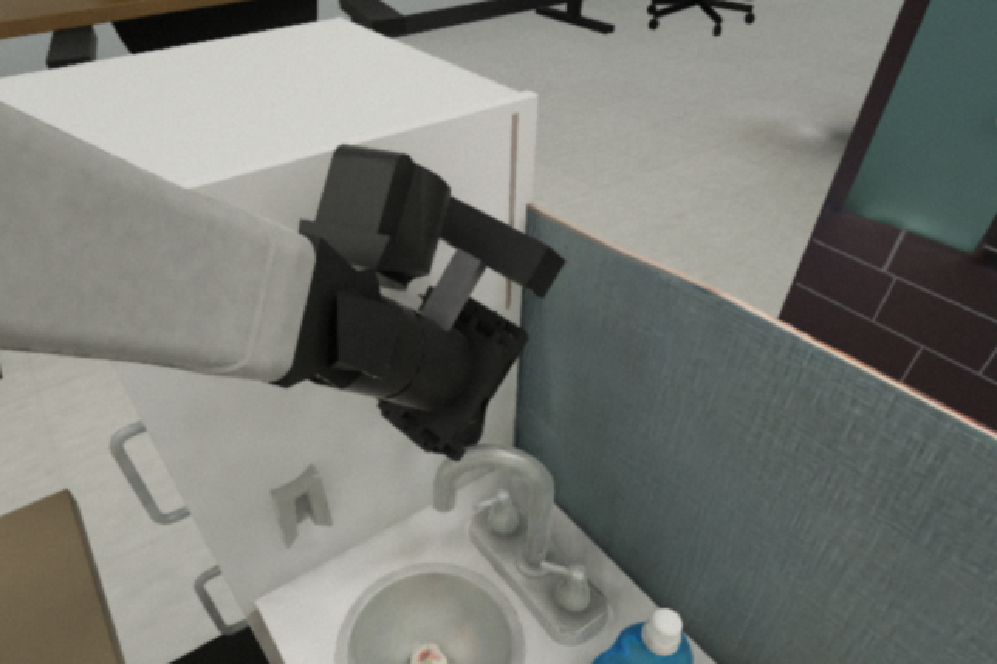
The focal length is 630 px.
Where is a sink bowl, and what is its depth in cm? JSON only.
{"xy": [466, 616], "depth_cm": 59.3}
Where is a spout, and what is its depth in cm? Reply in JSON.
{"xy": [541, 486], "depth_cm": 48.8}
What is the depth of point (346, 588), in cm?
57.9
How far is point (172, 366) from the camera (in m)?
0.203
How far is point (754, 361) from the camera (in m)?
0.365
